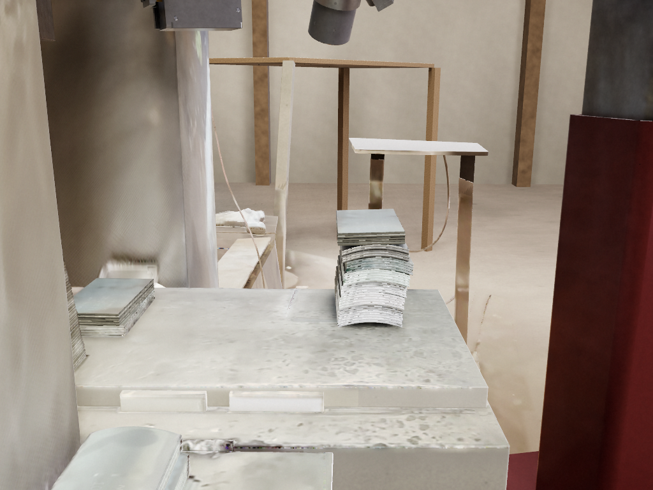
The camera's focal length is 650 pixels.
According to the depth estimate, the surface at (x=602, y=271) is 641mm from the camera.
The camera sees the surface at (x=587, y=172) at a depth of 659mm.
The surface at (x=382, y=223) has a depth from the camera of 657mm.
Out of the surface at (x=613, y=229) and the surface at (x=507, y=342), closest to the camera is the surface at (x=613, y=229).
